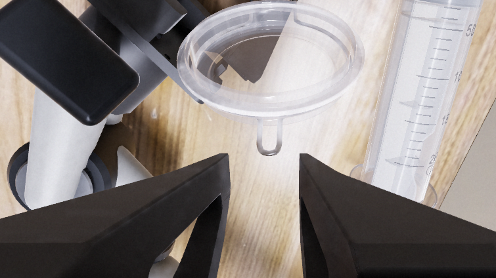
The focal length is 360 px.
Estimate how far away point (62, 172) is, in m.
0.19
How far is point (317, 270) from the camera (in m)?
0.09
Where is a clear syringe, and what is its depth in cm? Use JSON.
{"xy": [425, 0], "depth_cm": 21.1}
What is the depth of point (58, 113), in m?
0.19
